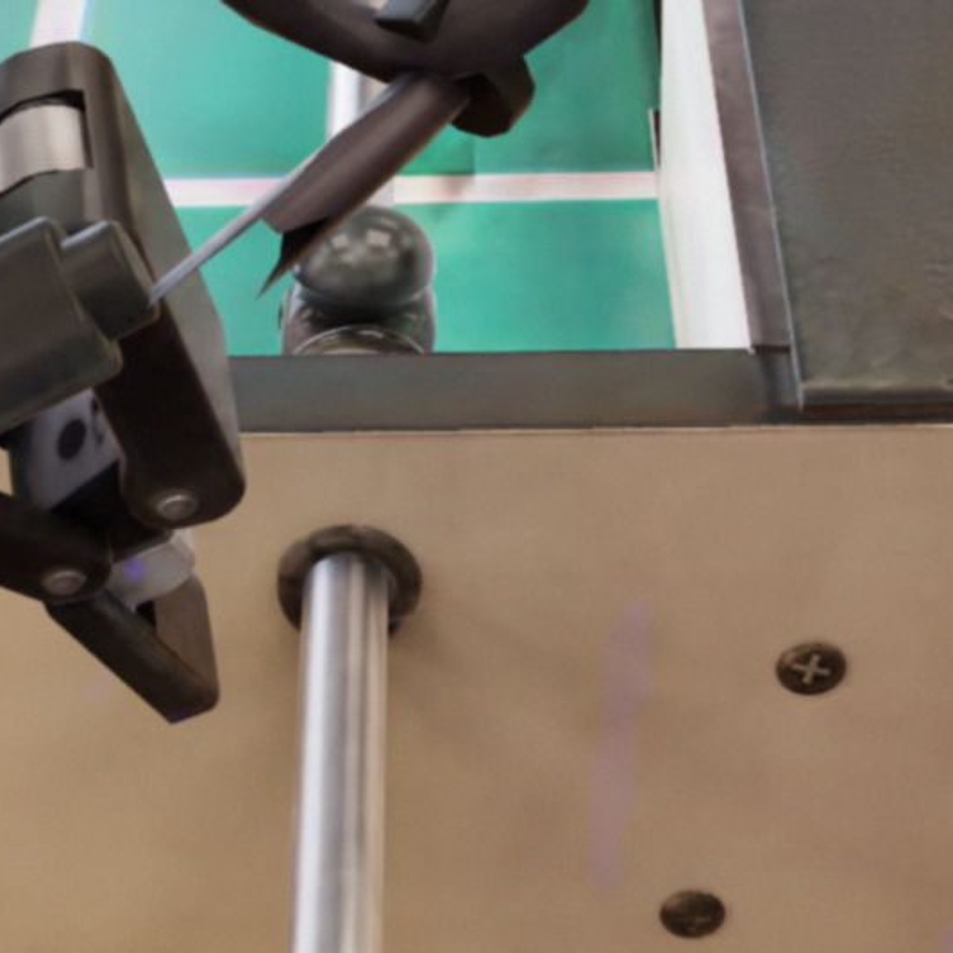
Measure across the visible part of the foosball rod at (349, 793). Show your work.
Physical size ≈ 1.6 cm
Opposite edges: (293, 790), (384, 795)
Apparent size = √((384 - 293)² + (795 - 790)²) = 91 px
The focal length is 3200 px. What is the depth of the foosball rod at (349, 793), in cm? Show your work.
Depth = focal length · physical size / apparent size = 3200 · 1.6 / 91 = 56.3 cm
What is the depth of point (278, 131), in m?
0.886
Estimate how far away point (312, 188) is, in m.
0.237
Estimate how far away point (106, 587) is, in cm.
39.6
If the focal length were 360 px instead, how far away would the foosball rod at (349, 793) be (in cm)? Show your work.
Depth = focal length · physical size / apparent size = 360 · 1.6 / 91 = 6.3 cm
